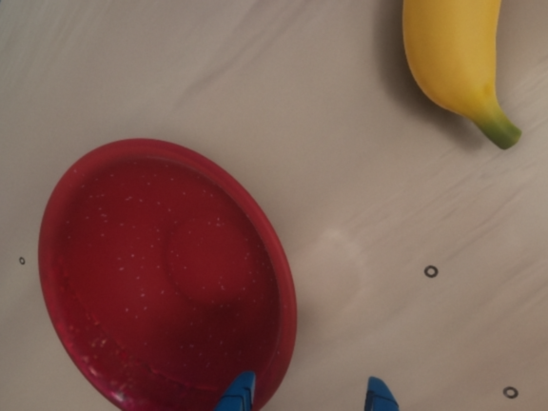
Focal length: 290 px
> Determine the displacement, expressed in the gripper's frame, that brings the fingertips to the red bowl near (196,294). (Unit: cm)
left: 7.1, down: 4.0, forward: 9.0
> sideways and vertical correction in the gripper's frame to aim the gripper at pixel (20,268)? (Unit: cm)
left: 25.3, down: 5.7
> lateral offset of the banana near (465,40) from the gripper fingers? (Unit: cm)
right: 6.7
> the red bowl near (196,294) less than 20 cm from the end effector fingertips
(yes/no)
yes
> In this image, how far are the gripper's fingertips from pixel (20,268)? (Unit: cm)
29.7
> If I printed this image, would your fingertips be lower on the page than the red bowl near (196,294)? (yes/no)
yes
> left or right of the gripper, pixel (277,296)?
left
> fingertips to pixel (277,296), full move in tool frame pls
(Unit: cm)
left: 1.0, down: 1.7, forward: 6.1
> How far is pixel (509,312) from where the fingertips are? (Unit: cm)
12.3
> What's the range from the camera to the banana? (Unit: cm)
11.4
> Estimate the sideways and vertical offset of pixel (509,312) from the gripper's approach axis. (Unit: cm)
right: 11.5, down: 1.1
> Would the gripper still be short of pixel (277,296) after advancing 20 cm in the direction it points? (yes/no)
no
